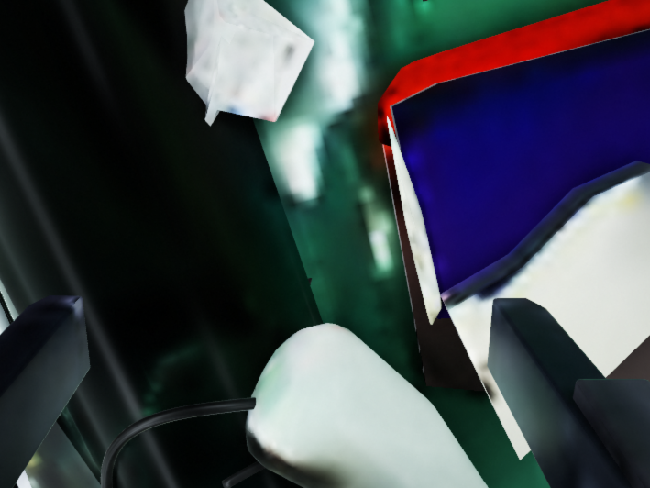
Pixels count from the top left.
The camera's distance to the spot at (336, 60) comes out to 30 centimetres.
The spot at (548, 155) appears at a camera distance of 28 centimetres.
distance from the spot at (108, 388) to the spot at (33, 360) is roughly 20 centimetres
As far as I can tell, the spot at (82, 72) is 25 centimetres from the camera.
The camera is separated from the spot at (26, 358) by 9 centimetres.
Taking the spot at (33, 360) as the reference, the spot at (108, 388) is farther away by 18 centimetres.
The range from the camera to the spot at (13, 338) is 10 centimetres.
